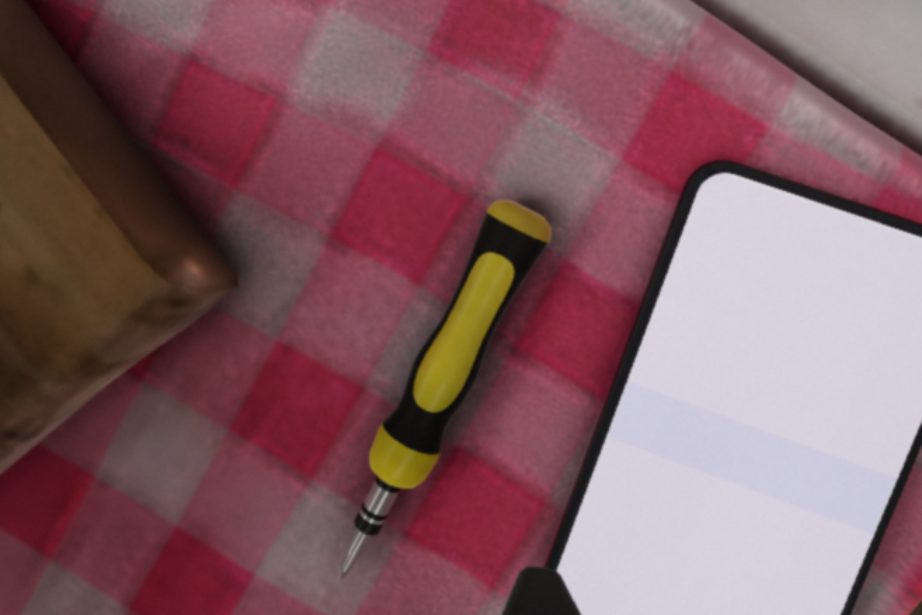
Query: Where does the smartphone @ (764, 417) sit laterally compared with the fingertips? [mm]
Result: About 61 mm to the right.
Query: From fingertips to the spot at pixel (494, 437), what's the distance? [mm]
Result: About 125 mm from the spot at pixel (494, 437).
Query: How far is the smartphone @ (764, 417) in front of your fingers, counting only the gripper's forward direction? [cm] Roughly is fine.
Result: Still 10 cm.
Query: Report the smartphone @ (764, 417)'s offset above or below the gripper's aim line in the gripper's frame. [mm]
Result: Move 39 mm down.
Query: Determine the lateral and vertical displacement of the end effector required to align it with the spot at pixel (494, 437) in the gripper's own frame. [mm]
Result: Shift 9 mm to the left and 54 mm down.
